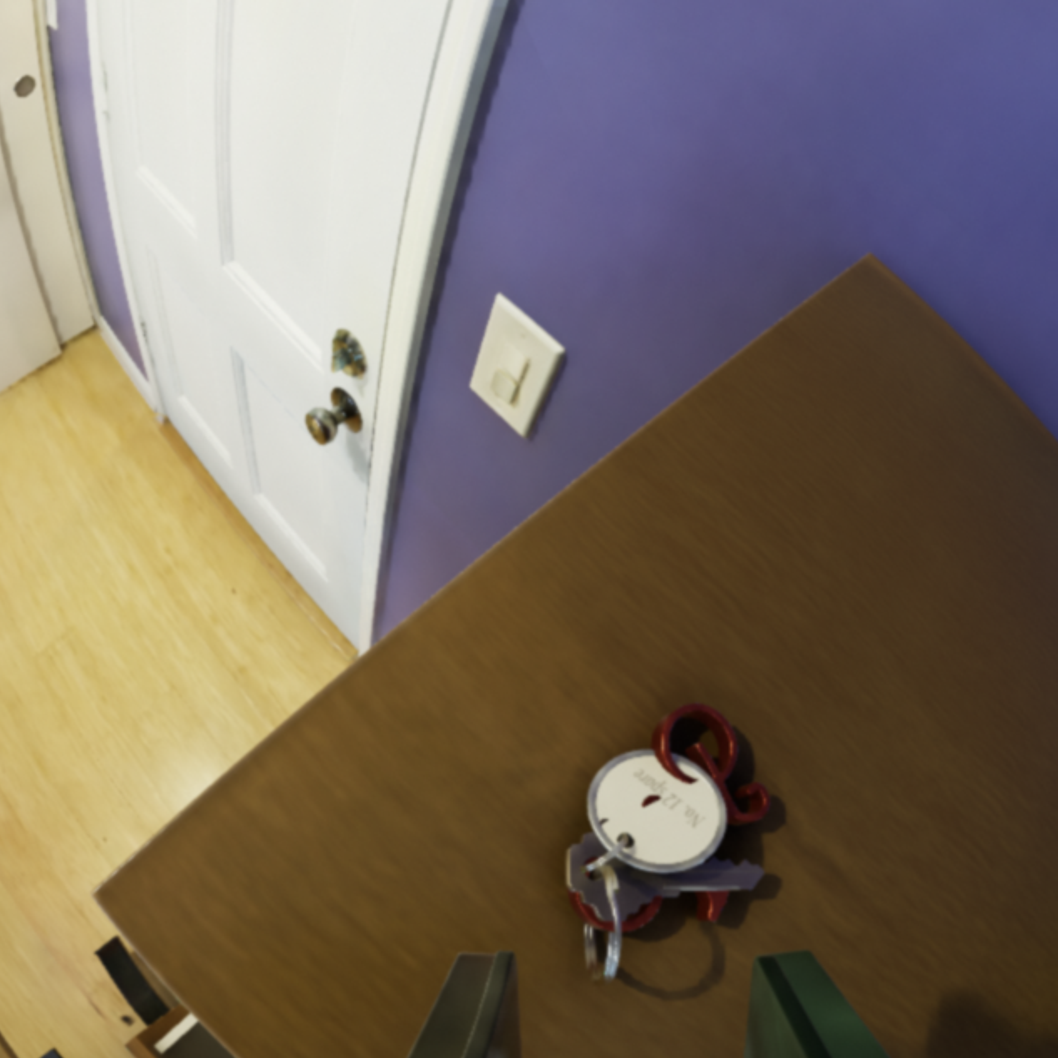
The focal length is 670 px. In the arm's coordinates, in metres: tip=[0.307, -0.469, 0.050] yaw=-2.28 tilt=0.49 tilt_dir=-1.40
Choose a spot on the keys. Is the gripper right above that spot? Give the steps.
Keys: pixel (666, 806)
Going straight down, the gripper lands at: (510, 962)
Error right in the picture: about 0.032 m
Error up in the picture: about 0.034 m
Picture right, in the arm's axes = (cos(yaw), sin(yaw)) = (cos(-2.28), sin(-2.28)) = (-0.651, -0.759)
Picture up, in the arm's axes = (-sin(yaw), cos(yaw)) = (0.759, -0.651)
Move = error right * picture right + error up * picture up = 0.032 * (-0.651, -0.759) + 0.034 * (0.759, -0.651) = (0.005, -0.046) m
New position = tip + move = (0.307, -0.469) + (0.005, -0.046) = (0.312, -0.515) m
Length of the move = sqrt(0.005^2 + (-0.046)^2) = 0.046 m
Lined up (within 0.02 m)? 0.046 >= 0.02, so no
